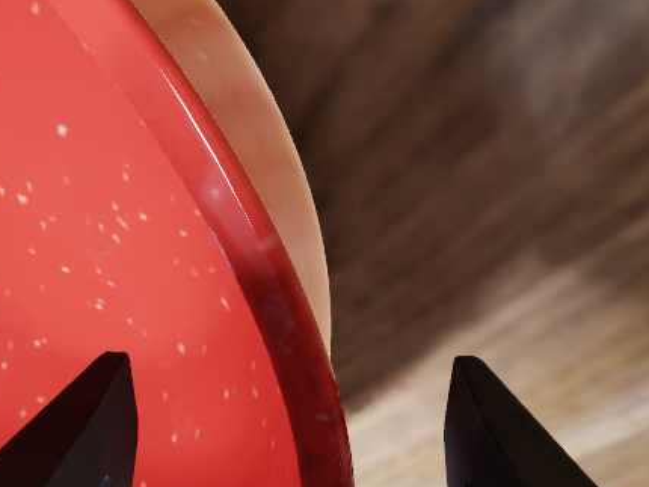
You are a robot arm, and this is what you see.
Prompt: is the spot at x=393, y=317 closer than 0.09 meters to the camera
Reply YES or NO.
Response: NO.

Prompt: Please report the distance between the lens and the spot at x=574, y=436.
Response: Around 0.145 meters.

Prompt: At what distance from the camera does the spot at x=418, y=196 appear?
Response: Around 0.132 meters.

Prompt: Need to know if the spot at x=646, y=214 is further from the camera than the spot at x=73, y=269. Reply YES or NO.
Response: NO.

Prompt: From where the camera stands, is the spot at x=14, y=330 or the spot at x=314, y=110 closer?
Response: The spot at x=314, y=110.

